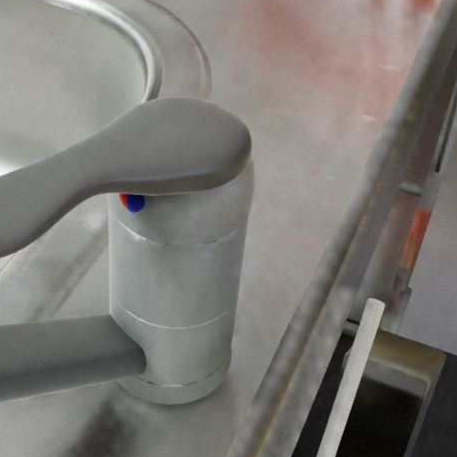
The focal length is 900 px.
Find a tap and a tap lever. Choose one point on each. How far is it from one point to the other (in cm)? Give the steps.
Tap: at (171, 264), depth ≈ 26.4 cm
Tap lever: at (185, 127), depth ≈ 25.1 cm
Difference across the image ≈ 4.0 cm
Depth difference = 26.4 − 25.1 = 1.3 cm
Distance = √(difference across the image² + depth difference²) = √(4.0² + 1.3²) = 4.2 cm
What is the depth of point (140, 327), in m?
0.286
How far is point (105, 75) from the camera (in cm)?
51.8
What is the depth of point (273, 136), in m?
0.430
